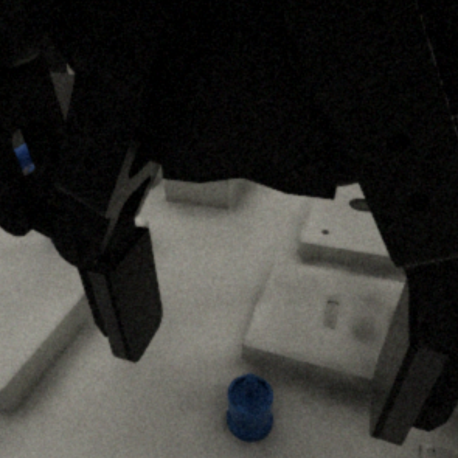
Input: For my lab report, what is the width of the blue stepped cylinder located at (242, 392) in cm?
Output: 1.2 cm
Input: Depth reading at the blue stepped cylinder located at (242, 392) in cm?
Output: 12.1 cm
